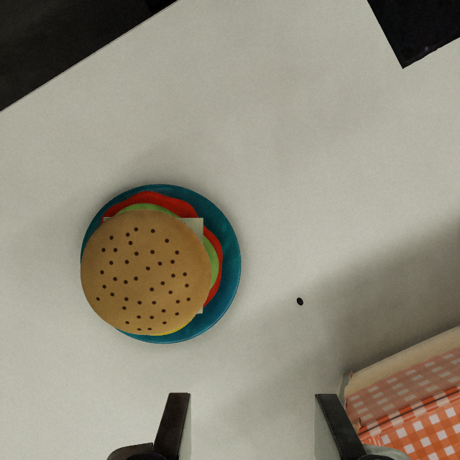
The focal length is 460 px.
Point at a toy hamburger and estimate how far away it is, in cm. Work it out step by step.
Position in the image: (149, 277)
Edges: (80, 272), (211, 272)
Size in the image = 211 − 80 = 131 px
Real size ≈ 6.6 cm
Distance from the camera = focal length × real size ÷ size in the image = 460 × 6.6 ÷ 131 = 23.2 cm
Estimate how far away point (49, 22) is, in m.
1.024
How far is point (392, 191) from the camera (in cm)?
28.7
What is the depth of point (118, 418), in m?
0.300
